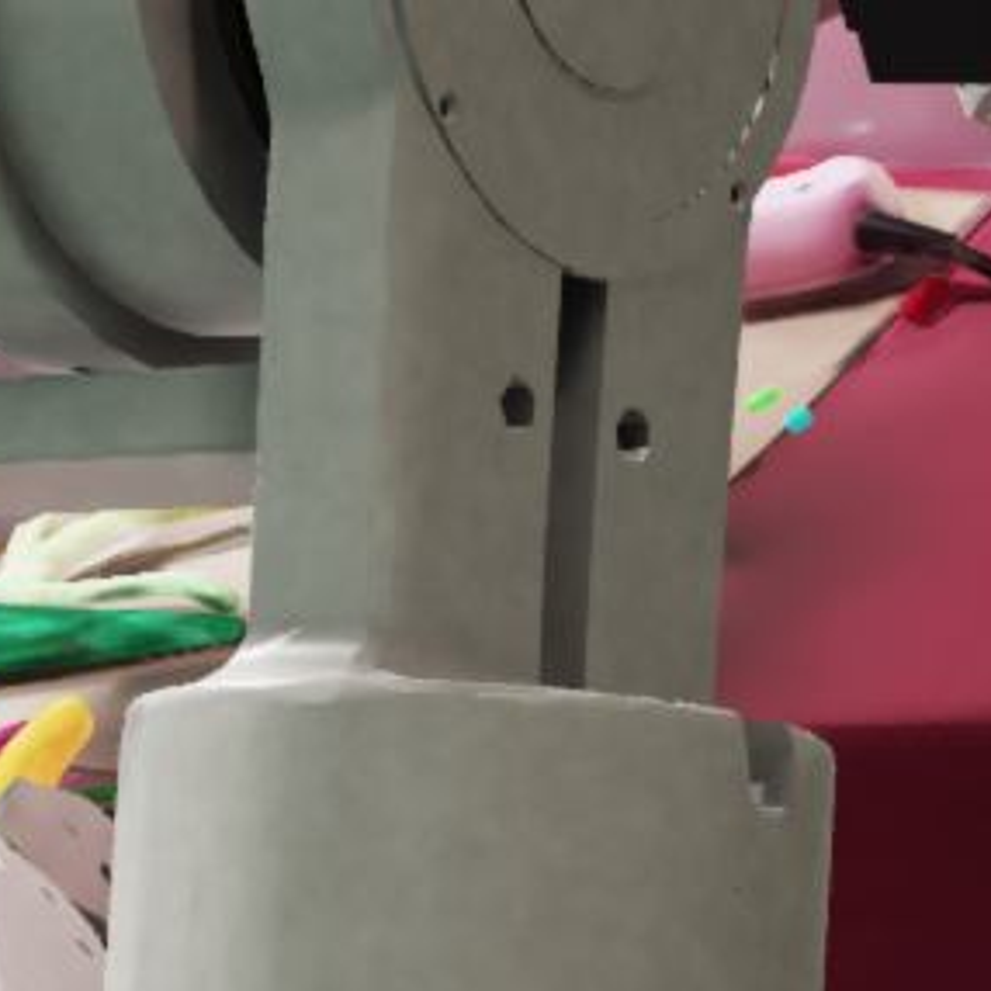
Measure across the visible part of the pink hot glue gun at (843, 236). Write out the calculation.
Actual span ~ 2.7 cm
Opposite edges: (827, 163), (852, 276)
Span in the image = sqrt((852 - 827)**2 + (276 - 163)**2) = 116 px
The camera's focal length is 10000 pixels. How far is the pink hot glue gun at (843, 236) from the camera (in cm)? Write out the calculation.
Distance = focal length * actual span / span in the image = 10000 * 2.7 / 116 = 232.8 cm
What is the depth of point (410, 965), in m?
1.26
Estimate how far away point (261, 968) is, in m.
1.27
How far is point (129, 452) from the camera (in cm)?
132.2
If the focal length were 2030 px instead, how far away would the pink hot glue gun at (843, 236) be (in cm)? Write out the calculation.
Distance = focal length * actual span / span in the image = 2030 * 2.7 / 116 = 47.2 cm
